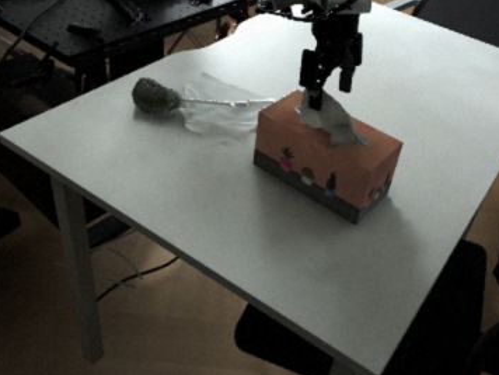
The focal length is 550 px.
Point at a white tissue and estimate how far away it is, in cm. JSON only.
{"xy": [338, 138], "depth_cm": 92.7}
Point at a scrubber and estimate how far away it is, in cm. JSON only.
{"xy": [146, 94], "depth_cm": 110.6}
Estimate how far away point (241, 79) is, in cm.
129.5
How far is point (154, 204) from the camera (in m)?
0.93
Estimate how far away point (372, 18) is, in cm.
169.2
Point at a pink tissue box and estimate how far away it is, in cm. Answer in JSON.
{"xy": [307, 156], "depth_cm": 95.2}
